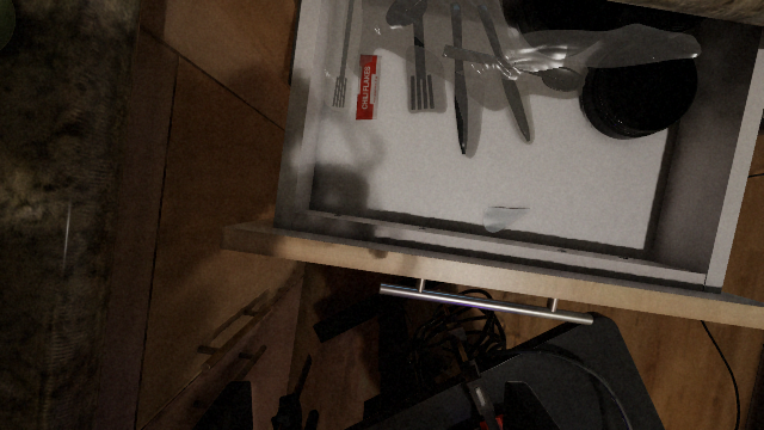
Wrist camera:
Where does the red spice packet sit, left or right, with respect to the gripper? left
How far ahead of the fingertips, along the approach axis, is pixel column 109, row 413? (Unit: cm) 13.8
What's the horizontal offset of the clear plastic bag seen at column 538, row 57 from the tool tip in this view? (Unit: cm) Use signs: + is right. 15.2
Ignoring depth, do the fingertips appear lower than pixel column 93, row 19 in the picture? Yes.
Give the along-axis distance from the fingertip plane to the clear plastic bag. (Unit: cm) 17.4
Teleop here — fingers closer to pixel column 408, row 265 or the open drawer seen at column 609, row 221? pixel column 408, row 265
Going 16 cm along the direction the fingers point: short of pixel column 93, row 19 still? No.
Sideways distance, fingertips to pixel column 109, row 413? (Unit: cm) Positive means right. -25.3
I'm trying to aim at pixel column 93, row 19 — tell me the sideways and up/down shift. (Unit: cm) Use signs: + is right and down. -17.7, -18.0
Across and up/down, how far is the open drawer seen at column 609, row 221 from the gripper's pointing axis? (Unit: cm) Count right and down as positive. 24.8, -4.2
